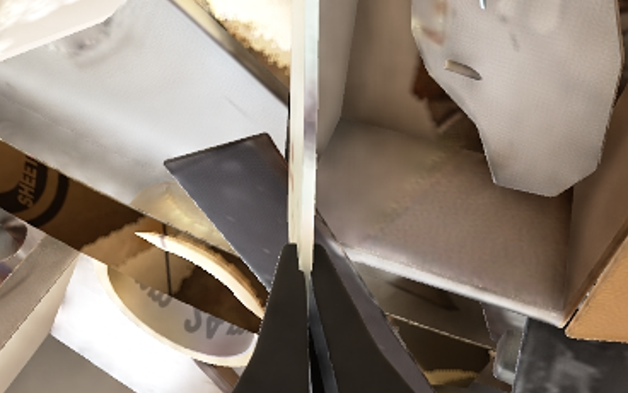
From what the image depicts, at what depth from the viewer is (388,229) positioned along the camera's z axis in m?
0.199

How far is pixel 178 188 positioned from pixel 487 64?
0.169 m

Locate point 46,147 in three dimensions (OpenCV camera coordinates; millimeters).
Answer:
(-148, -27, 332)

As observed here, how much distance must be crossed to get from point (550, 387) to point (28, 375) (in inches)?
16.57

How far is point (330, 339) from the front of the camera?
93 mm

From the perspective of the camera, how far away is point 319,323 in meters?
0.099

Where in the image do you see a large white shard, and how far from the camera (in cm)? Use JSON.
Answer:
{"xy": [528, 38], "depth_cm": 17.7}

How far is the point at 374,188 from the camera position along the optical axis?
21.1cm

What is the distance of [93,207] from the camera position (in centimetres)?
28.5

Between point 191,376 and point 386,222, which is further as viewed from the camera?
point 191,376

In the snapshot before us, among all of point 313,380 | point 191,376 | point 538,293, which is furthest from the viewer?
point 191,376

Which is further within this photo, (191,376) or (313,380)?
(191,376)

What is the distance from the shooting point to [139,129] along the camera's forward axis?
0.294m

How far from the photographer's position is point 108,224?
0.288 meters

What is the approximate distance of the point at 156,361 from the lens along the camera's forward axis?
46.8 cm

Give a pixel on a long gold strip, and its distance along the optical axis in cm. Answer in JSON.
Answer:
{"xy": [89, 212], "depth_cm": 28.8}

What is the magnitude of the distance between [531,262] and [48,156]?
261mm

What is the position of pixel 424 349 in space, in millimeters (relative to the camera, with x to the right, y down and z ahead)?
(49, 68, 288)

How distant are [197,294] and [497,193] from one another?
0.501 ft
